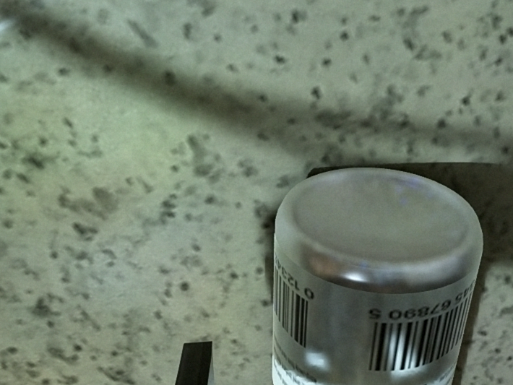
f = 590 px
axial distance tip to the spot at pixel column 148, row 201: 1.9 cm
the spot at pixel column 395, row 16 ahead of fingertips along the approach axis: 0.7 cm
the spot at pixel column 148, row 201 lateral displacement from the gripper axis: left 6.0 cm
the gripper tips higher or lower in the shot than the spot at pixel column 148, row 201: lower
